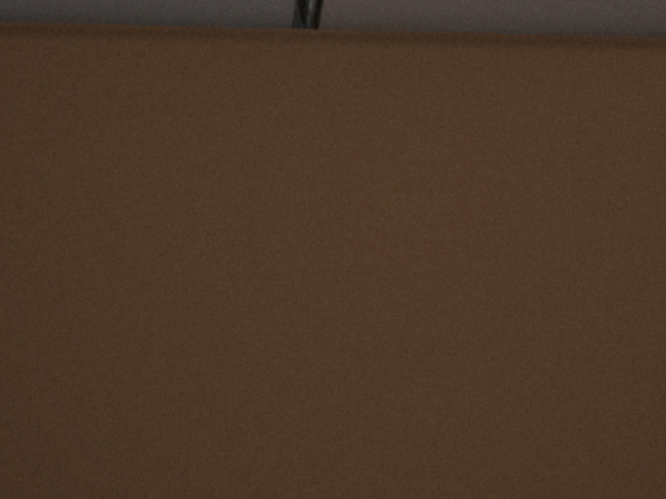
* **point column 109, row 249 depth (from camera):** 23.8cm
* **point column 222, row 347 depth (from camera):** 22.8cm
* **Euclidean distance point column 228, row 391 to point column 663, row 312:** 5.8cm
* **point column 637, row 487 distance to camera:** 21.8cm
